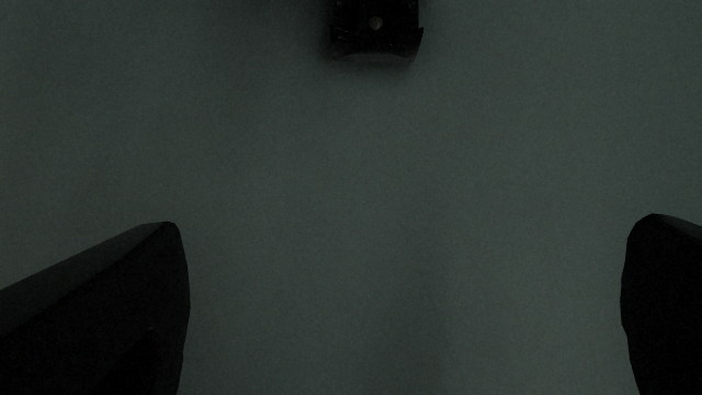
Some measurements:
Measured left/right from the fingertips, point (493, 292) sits 29 mm to the right.
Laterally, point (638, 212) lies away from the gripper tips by 67 mm to the right.
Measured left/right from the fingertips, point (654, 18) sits 77 mm to the right.
